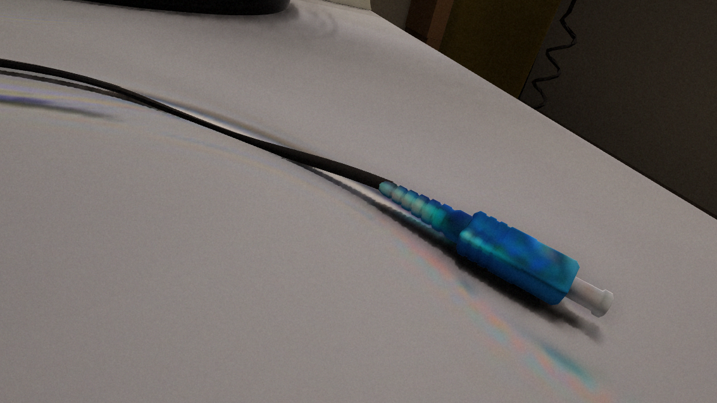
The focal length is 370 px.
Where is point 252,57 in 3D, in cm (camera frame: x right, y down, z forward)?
(-5.2, -7.1, 18.5)

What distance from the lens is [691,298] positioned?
9.0cm

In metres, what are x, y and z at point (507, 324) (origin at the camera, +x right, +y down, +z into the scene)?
(0.029, 0.024, 0.071)

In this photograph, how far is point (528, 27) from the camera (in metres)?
0.518

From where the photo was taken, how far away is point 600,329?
0.075 metres

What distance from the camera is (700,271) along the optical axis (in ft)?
0.337

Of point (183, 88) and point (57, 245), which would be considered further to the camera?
point (183, 88)

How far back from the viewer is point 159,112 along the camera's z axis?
0.114 metres

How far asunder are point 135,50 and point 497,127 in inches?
6.40

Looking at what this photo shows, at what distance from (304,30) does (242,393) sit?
0.892ft

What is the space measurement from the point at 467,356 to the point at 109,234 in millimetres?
67

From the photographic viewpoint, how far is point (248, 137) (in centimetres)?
10.9

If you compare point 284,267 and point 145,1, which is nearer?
point 284,267

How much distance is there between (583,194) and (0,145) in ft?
0.548

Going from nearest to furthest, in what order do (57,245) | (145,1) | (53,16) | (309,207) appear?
(57,245)
(309,207)
(53,16)
(145,1)

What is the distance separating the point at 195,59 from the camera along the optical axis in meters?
0.163

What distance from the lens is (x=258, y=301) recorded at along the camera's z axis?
64mm
